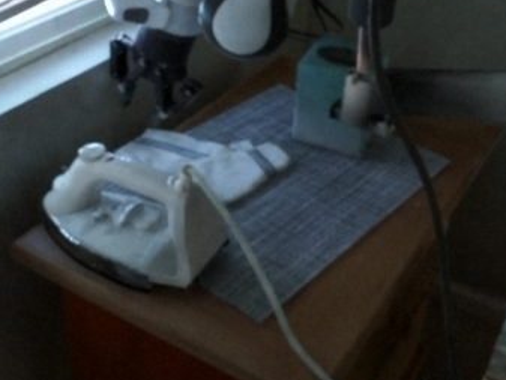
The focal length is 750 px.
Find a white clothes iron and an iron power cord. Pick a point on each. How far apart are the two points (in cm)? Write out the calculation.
White clothes iron: at (122, 257), depth ≈ 83.8 cm
Iron power cord: at (311, 365), depth ≈ 74.3 cm
Offset in the image plane ≈ 22.9 cm
Depth offset = 83.8 - 74.3 = 9.5 cm
Straight-line distance = √(offset in the image plane² + depth offset²) = √(22.9² + 9.5²) = 24.8 cm
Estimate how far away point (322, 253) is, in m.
0.922
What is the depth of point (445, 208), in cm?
102.7
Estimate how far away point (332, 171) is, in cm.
107.5
